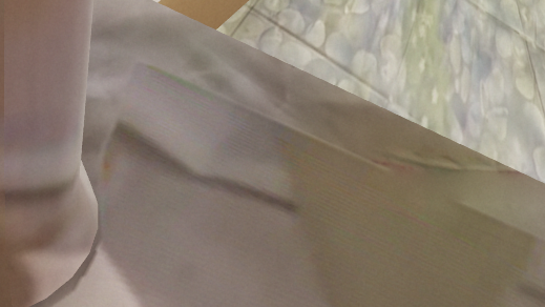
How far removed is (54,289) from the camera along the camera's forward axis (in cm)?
26.4

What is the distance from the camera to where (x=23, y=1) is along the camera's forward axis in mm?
184

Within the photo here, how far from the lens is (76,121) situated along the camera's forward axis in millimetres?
236

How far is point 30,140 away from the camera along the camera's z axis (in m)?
0.22

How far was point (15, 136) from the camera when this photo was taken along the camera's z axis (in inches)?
8.38

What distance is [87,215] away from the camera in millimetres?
276
